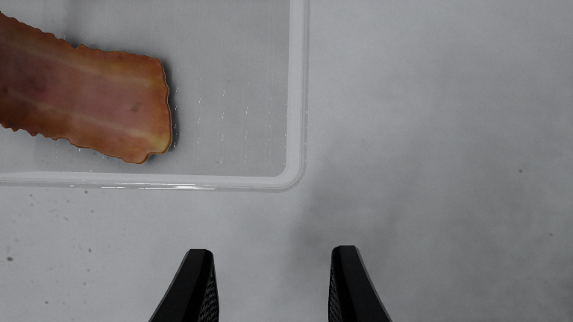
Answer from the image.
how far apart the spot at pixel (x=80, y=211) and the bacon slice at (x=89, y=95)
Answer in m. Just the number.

0.054

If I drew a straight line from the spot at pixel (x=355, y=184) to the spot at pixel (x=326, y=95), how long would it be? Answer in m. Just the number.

0.044

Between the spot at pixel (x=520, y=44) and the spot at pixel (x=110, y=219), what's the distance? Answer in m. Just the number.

0.209

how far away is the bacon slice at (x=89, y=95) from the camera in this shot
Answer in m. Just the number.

0.232

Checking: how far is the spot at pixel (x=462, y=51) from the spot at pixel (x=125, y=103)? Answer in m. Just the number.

0.159

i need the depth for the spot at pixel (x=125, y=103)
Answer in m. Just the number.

0.231

